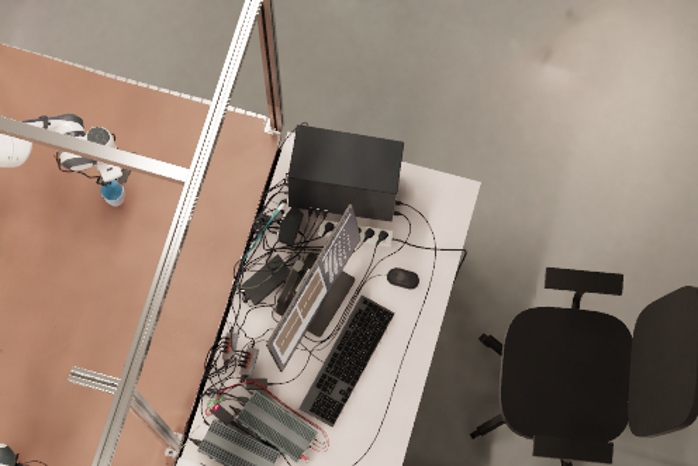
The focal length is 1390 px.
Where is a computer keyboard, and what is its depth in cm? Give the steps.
Pixel: (353, 337)
Edges: (315, 417), (378, 304)
Size in pixels = sqrt((378 - 315)**2 + (417 - 304)**2) = 129 px
Real size ~ 44.0 cm
Depth = focal length * real size / size in pixels = 1390 * 44.0 / 129 = 474.1 cm
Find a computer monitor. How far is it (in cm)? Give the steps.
Pixel: (308, 287)
Edges: (273, 358), (356, 221)
Size in pixels = sqrt((356 - 273)**2 + (358 - 221)**2) = 160 px
Real size ~ 53.0 cm
Depth = focal length * real size / size in pixels = 1390 * 53.0 / 160 = 460.4 cm
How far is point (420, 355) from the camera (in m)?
4.682
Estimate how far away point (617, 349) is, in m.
4.911
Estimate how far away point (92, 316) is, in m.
4.747
